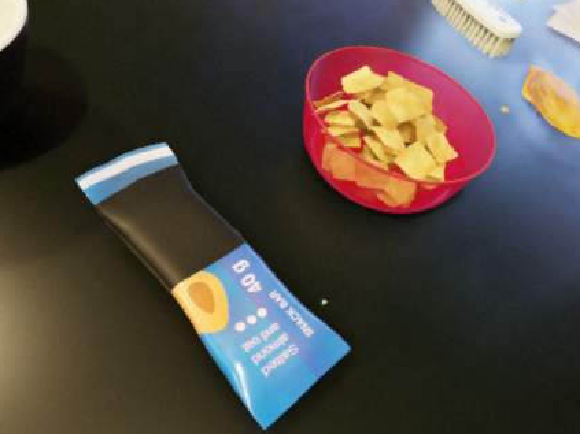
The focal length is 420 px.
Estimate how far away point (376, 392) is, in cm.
18.9
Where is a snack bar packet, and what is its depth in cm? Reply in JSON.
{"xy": [283, 332], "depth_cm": 18.0}
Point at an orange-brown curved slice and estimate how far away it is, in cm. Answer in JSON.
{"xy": [554, 110], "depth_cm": 37.3}
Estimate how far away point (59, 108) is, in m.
0.238
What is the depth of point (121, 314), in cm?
18.0
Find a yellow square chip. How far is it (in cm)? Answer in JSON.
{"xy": [425, 163], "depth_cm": 25.4}
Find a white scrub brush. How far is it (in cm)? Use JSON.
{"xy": [490, 21], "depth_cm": 40.1}
